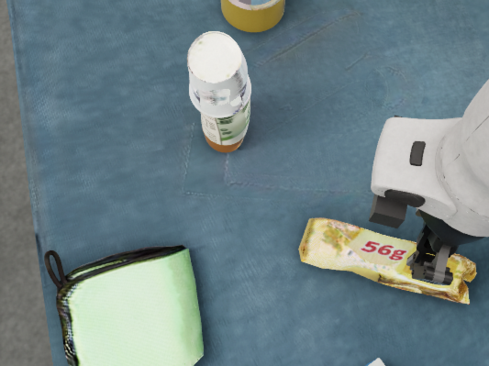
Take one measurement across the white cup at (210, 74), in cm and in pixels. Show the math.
Physical size ≈ 6.1 cm
Edge pixels: (189, 76), (247, 72)
Size in the image = √((247 - 189)² + (76 - 72)²) = 58 px
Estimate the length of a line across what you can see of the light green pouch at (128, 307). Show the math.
Physical size ≈ 15.4 cm
Edge pixels: (57, 311), (198, 305)
Size in the image = √((198 - 57)² + (311 - 305)²) = 141 px
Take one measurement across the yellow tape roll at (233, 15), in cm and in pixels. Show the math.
Physical size ≈ 8.3 cm
Edge pixels: (223, 16), (282, 16)
Size in the image = 282 - 223 = 59 px
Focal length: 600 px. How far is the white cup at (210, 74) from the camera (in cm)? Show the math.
Depth = focal length · physical size / size in the image = 600 · 6.1 / 58 = 63.1 cm
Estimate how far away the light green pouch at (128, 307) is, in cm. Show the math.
Depth = focal length · physical size / size in the image = 600 · 15.4 / 141 = 65.5 cm
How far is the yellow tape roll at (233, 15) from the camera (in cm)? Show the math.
Depth = focal length · physical size / size in the image = 600 · 8.3 / 59 = 84.4 cm
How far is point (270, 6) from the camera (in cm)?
80.8
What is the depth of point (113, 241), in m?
0.74
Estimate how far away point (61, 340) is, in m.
0.69
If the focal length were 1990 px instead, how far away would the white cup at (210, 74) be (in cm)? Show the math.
Depth = focal length · physical size / size in the image = 1990 · 6.1 / 58 = 209.3 cm
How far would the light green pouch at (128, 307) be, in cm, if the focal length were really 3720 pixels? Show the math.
Depth = focal length · physical size / size in the image = 3720 · 15.4 / 141 = 406.3 cm
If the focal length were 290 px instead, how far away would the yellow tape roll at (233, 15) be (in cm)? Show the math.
Depth = focal length · physical size / size in the image = 290 · 8.3 / 59 = 40.8 cm
